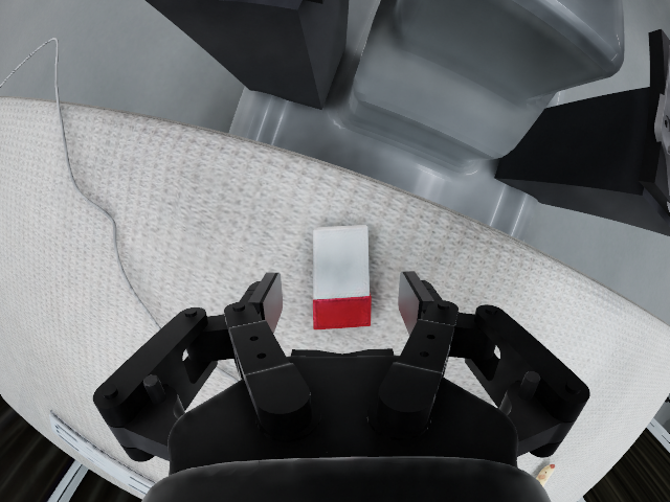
how far left-right is the spot at (545, 31) relative to the hand
Answer: Right by 16.6 centimetres
What forward advance puts the fingertips level with the spot at (545, 31)?
Answer: About 5.6 centimetres
Along the approach vector, what's the offset from the TCP to the spot at (199, 7)?
Answer: About 7.7 centimetres
Tell me whether the spot at (512, 44) sits left of the fingers.
Answer: Nope
Operator question: is the spot at (199, 7) on the right of the gripper?
Answer: Nope
